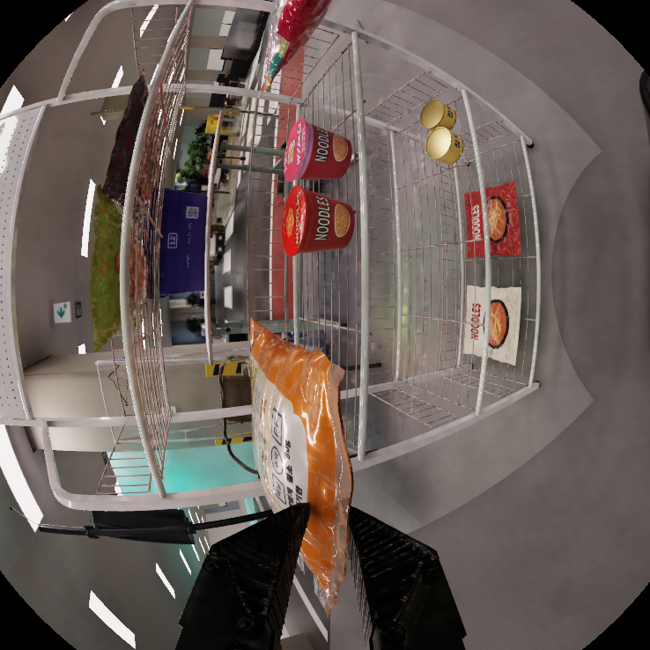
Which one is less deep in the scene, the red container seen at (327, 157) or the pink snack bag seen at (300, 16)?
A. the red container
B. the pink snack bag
B
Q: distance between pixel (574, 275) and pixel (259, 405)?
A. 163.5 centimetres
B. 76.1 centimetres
B
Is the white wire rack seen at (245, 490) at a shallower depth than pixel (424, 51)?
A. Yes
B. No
A
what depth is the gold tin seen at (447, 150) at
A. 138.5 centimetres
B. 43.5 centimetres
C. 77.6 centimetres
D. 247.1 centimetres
B
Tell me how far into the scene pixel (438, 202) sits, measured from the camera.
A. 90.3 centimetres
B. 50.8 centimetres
A
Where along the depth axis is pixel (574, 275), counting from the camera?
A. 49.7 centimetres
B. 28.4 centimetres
A
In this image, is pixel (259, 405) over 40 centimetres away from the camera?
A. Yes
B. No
B
